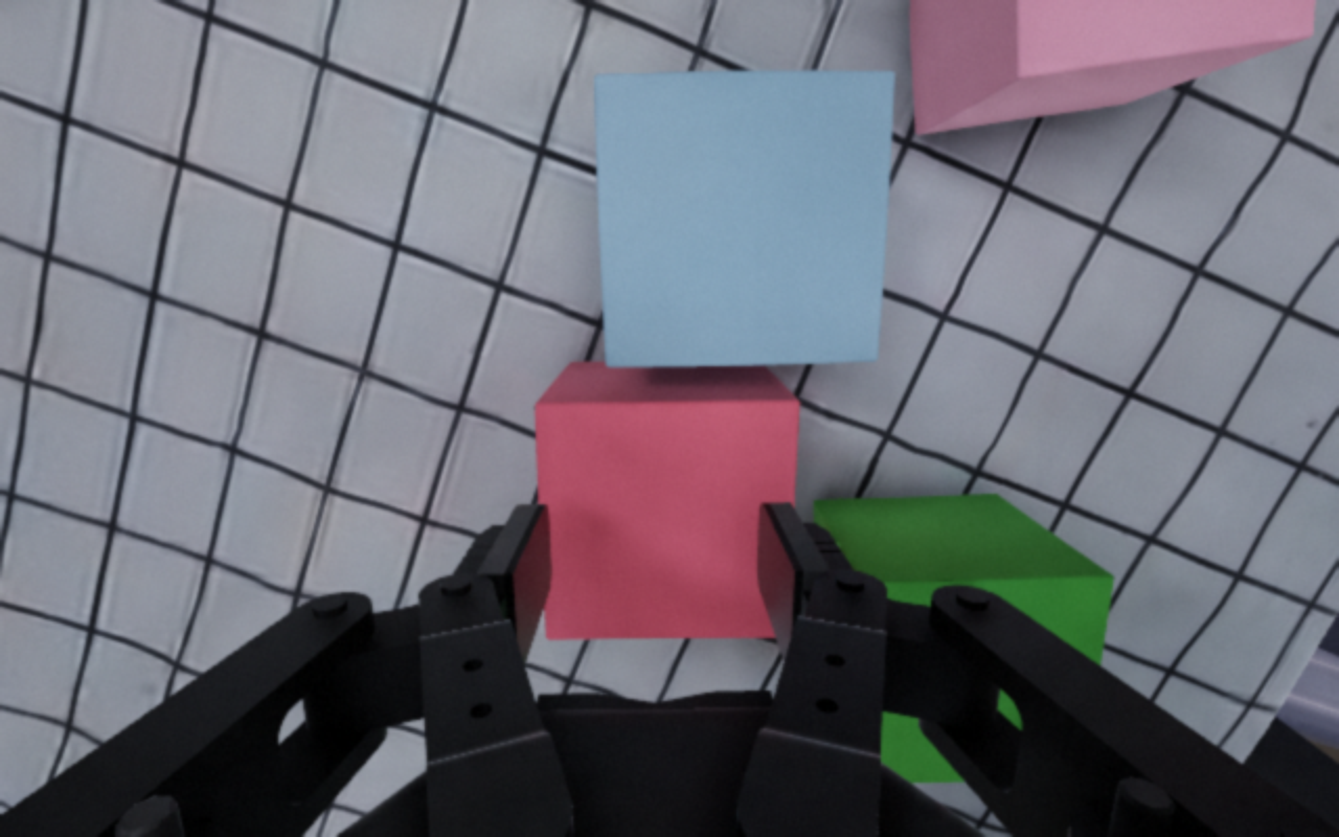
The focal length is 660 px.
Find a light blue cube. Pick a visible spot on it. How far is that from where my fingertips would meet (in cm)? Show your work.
Where the fingertips would meet: pixel (654, 548), depth ≈ 15.3 cm
Light blue cube: pixel (708, 168), depth ≈ 16.0 cm
Ahead = object depth - fingertip depth = 16.0 - 15.3 = 0.7 cm
Right of the fingertips ≈ 1.3 cm
Down from the fingertips ≈ -9.1 cm
Distance = √(ahead² + right² + down²) = √(0.7² + 1.3² + (-9.1)²) = 9.2 cm
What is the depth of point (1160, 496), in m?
0.252
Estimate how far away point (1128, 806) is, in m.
0.068
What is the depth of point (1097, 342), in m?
0.240
